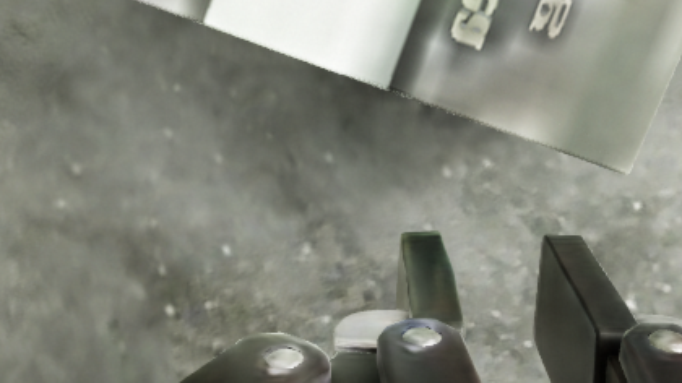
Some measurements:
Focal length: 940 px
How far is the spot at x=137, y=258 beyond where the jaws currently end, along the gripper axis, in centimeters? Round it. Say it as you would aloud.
eleven centimetres
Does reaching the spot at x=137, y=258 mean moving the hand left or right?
left
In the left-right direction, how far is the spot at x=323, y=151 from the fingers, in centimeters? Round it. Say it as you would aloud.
three centimetres to the left
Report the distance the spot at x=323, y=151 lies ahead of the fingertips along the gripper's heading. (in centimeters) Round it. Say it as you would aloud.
twelve centimetres
